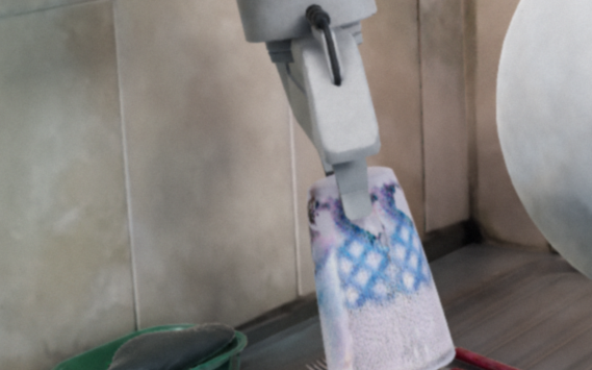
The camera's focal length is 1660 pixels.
I need to know if the patterned cup seen at (387, 295) is closer than 0.83 m to the camera.
Answer:
No.
I need to know if point (242, 321) is closer than 2 m to the camera.
Answer:
Yes.
I need to know if point (37, 168) is closer than 2 m to the camera.
Answer:
Yes.
I need to know if point (307, 178) is closer than 0.9 m to the camera.
Answer:
No.
I need to know if point (468, 138) is closer than 1.2 m to the camera.
Answer:
No.
